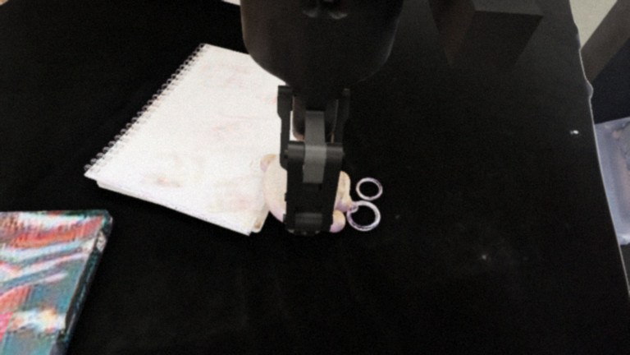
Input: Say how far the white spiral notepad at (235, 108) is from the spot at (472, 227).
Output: 24.5 cm
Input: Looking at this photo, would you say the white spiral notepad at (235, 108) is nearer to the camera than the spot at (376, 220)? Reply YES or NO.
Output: NO
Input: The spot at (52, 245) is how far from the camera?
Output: 26.6 cm
